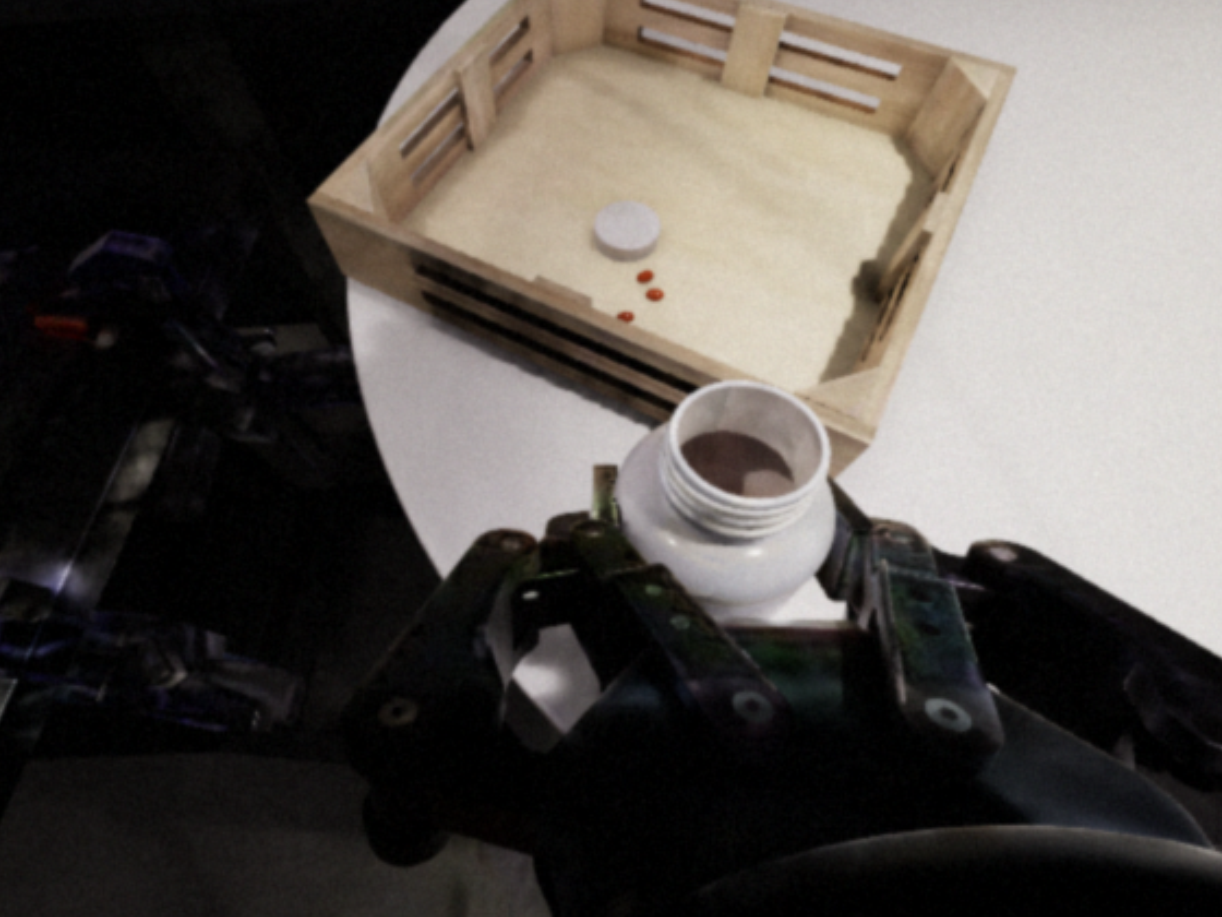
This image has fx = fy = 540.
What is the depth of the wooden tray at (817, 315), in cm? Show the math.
Physical size ≈ 30.0 cm
Opposite edges: (424, 83), (933, 281)
Size in the image = √((933 - 424)² + (281 - 83)²) = 546 px
Depth = focal length · physical size / size in the image = 540 · 30.0 / 546 = 29.7 cm
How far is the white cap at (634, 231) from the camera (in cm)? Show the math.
Physical size ≈ 3.9 cm
Opposite edges: (594, 231), (659, 231)
Size in the image = 659 - 594 = 65 px
Depth = focal length · physical size / size in the image = 540 · 3.9 / 65 = 32.4 cm
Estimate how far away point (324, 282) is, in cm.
135.9
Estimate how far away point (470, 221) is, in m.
0.34
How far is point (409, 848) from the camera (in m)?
0.08
